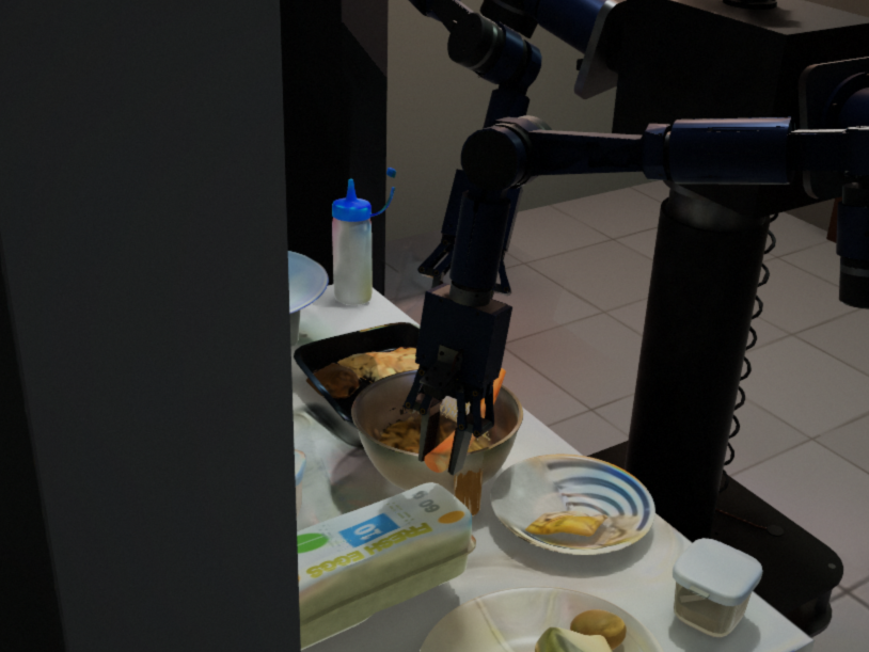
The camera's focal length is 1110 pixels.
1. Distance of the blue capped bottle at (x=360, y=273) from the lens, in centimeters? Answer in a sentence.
Looking through the camera, the blue capped bottle at (x=360, y=273) is about 180.7 cm away.
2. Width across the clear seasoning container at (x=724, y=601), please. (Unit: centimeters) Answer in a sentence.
Side to side, the width of the clear seasoning container at (x=724, y=601) is about 9.2 cm.
